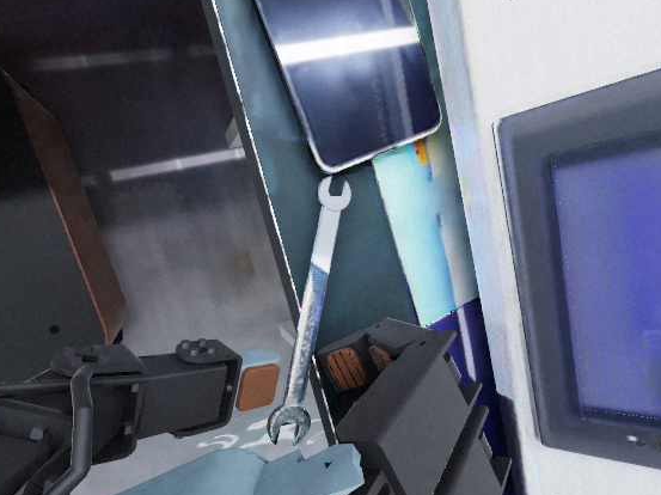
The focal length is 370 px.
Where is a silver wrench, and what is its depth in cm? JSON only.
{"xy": [330, 225], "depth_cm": 17.5}
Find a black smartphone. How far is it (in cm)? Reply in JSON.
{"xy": [353, 110], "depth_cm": 16.8}
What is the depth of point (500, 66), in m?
0.139
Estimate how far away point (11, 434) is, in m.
0.093
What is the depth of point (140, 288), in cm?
79.7
